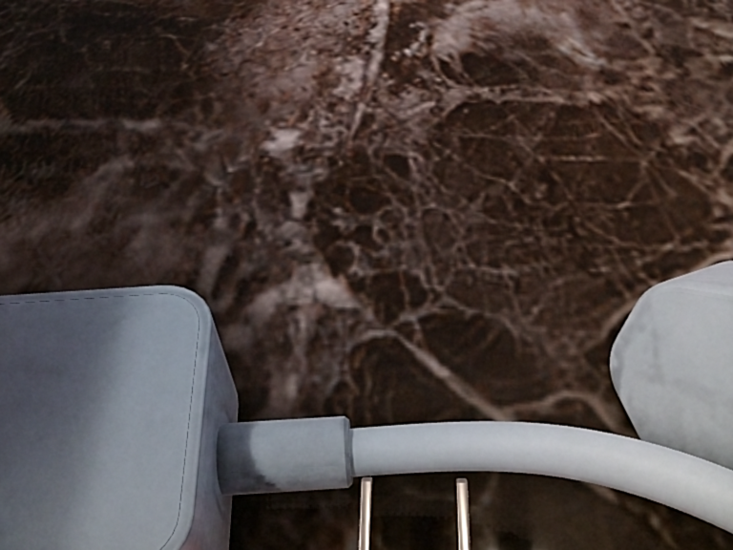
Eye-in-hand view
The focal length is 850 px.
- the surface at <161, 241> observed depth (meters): 0.167
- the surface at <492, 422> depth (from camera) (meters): 0.115
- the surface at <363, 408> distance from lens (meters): 0.141
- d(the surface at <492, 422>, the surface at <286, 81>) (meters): 0.111
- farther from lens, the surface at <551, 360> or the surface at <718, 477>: surface at <551, 360>
